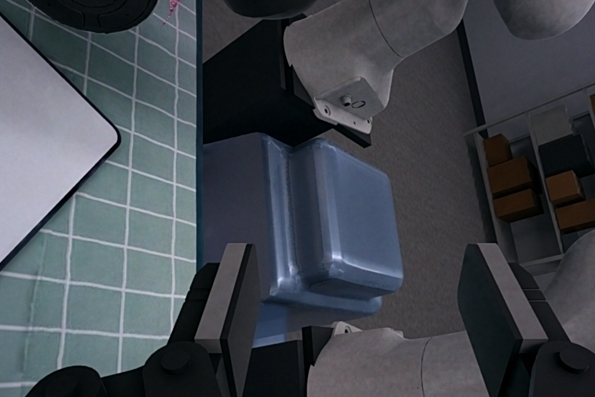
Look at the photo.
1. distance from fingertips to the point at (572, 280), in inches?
Distance is 13.9 in.
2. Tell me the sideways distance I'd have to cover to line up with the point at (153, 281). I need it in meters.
About 0.170 m left, I think.
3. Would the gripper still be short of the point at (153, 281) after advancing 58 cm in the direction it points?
no
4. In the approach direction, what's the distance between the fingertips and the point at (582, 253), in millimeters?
I'd say 238 mm.
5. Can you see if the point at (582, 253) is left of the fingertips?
no
